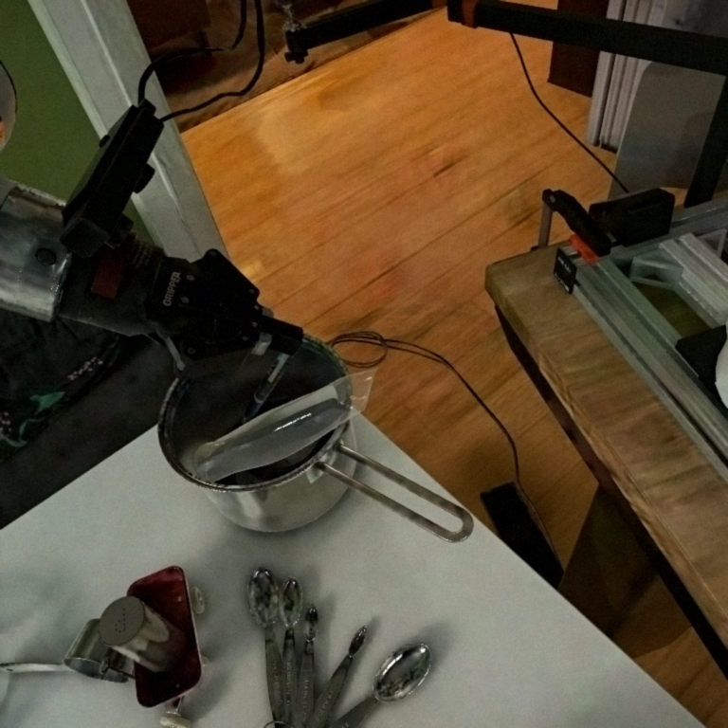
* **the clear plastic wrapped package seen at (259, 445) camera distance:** 49.8 cm
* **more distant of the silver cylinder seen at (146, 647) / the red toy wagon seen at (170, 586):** the red toy wagon
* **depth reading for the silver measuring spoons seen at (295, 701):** 43.7 cm
